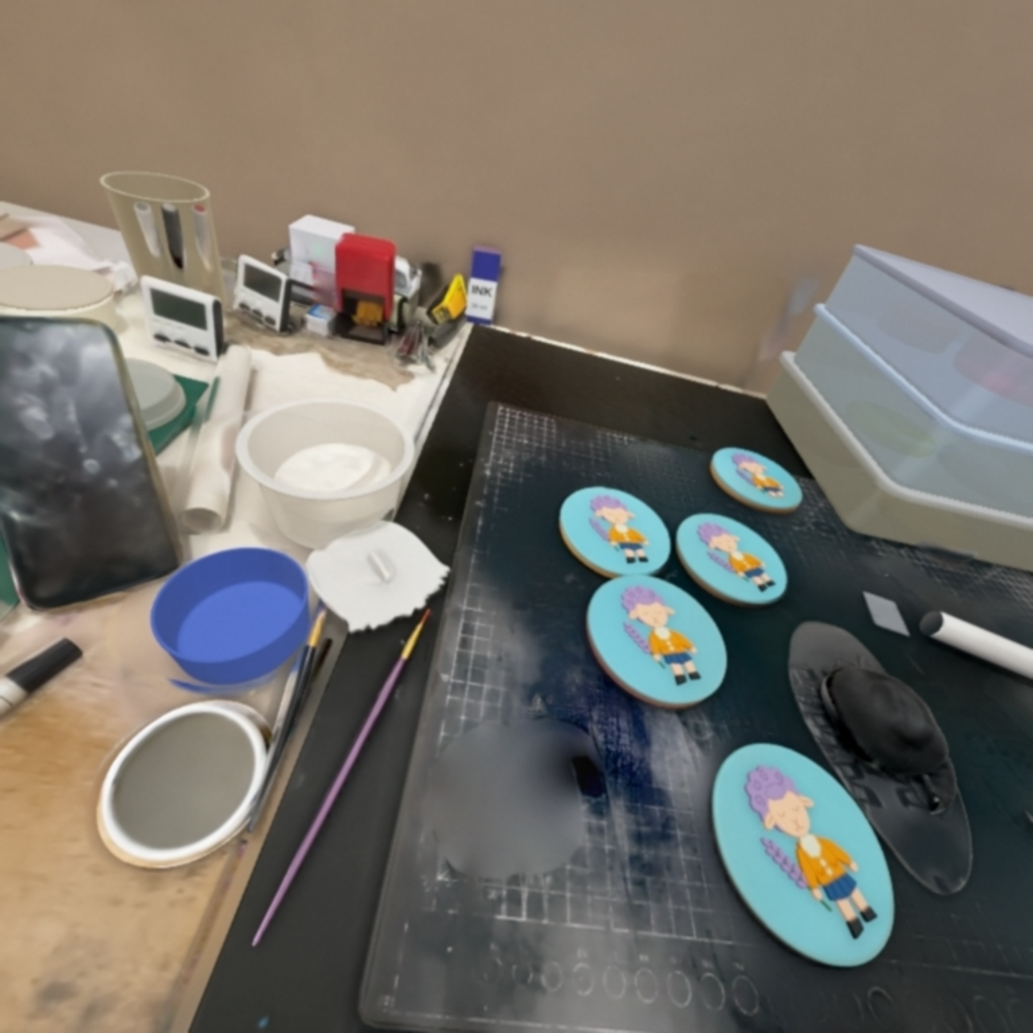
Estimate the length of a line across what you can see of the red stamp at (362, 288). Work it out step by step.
Physical size ≈ 6.5 cm
Edge pixels: (334, 287), (394, 290)
Apparent size = √((394 - 334)² + (290 - 287)²) = 60 px
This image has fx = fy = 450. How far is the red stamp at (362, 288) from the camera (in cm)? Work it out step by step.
Distance = focal length × physical size / apparent size = 450 × 6.5 / 60 = 48.8 cm
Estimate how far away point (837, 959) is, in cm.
20.8
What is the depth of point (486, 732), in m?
0.252
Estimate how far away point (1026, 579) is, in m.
0.487
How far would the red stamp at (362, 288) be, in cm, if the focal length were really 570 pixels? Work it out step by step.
Distance = focal length × physical size / apparent size = 570 × 6.5 / 60 = 61.8 cm
